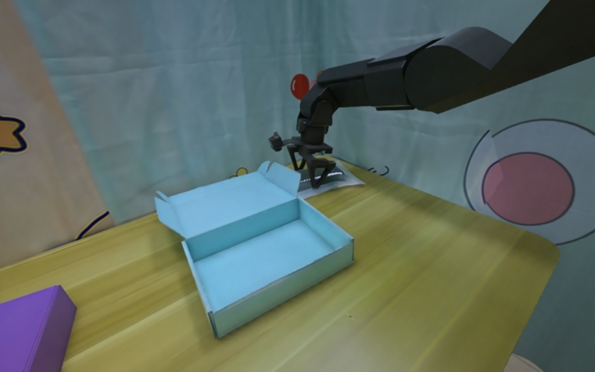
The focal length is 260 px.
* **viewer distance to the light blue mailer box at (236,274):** 41.2 centimetres
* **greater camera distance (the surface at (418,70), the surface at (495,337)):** the surface at (418,70)
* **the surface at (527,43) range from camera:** 27.5 centimetres
